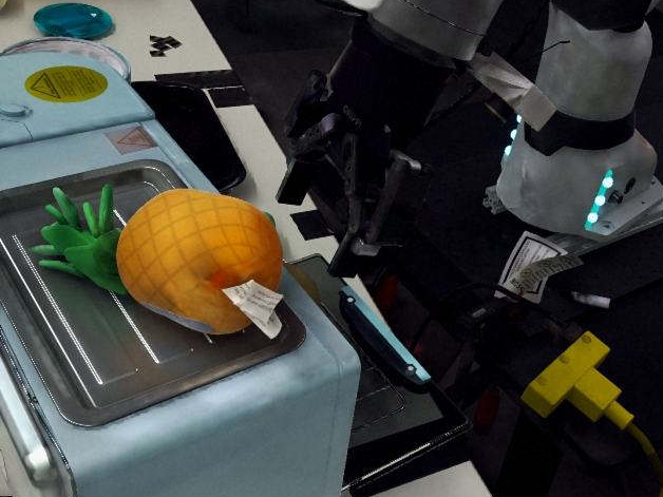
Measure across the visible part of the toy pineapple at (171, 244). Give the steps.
True span: about 7.8 cm
Edges: (147, 307), (194, 189)
Span in pixels = sqrt((194 - 147)^2 + (307 - 189)^2) = 127 px
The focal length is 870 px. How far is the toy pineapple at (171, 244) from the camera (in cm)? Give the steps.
Distance = focal length * true span / span in pixels = 870 * 7.8 / 127 = 53.4 cm
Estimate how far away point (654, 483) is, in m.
1.730
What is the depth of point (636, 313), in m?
0.998
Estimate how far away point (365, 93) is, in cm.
55.9
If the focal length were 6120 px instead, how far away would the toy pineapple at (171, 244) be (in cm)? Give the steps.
Distance = focal length * true span / span in pixels = 6120 * 7.8 / 127 = 375.9 cm
